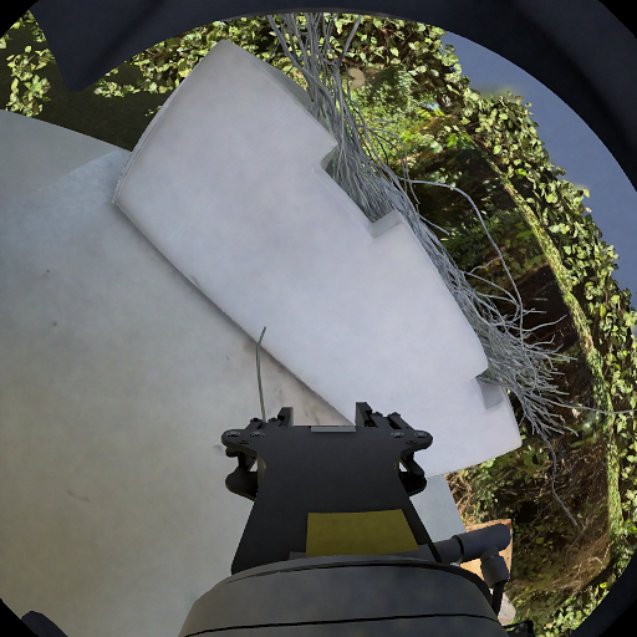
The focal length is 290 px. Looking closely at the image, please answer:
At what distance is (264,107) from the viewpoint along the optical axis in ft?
0.616

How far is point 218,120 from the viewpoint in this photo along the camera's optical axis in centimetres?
19.6

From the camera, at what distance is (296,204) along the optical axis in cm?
23.1

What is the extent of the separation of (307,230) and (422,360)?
0.604ft

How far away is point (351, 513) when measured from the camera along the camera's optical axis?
6.1cm

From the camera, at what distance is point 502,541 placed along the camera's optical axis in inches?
2.04

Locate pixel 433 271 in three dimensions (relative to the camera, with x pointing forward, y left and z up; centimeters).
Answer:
(24.9, -10.4, 4.2)

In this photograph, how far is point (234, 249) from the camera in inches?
10.24

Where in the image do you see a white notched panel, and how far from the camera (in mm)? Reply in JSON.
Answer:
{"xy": [396, 339], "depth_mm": 294}

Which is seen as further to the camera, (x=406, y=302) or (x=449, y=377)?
(x=449, y=377)

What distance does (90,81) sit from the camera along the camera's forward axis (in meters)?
0.008

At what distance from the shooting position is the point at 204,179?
0.743 ft

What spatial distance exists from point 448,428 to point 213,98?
0.474 metres

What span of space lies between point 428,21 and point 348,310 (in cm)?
27.5

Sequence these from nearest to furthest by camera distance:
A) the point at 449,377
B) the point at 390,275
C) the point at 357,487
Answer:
1. the point at 357,487
2. the point at 390,275
3. the point at 449,377

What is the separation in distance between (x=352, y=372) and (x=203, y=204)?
0.776 feet

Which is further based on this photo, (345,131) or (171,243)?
(345,131)

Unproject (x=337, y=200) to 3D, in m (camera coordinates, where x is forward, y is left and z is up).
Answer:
(0.225, -0.016, 0.096)
